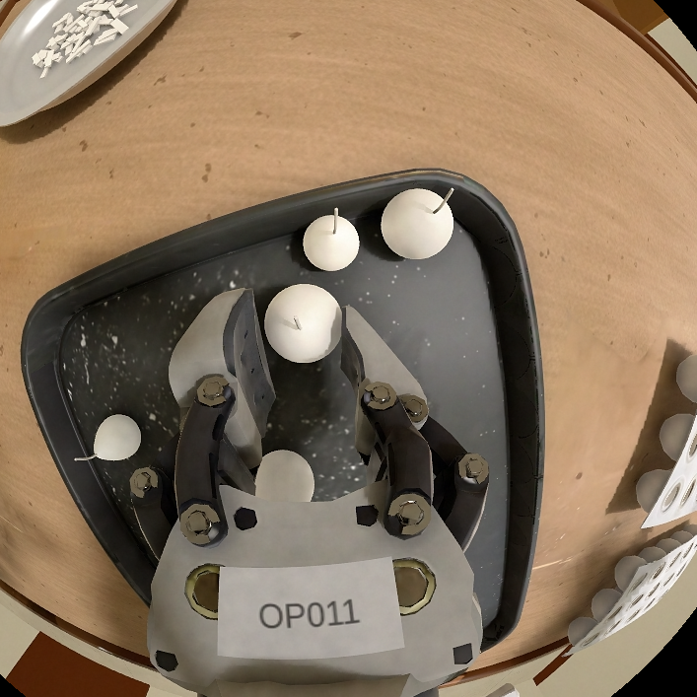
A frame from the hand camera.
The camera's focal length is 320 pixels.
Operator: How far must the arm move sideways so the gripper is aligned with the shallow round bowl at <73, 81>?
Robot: Left: 0.133 metres
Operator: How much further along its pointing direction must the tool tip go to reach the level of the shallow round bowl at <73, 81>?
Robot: Approx. 0.094 metres
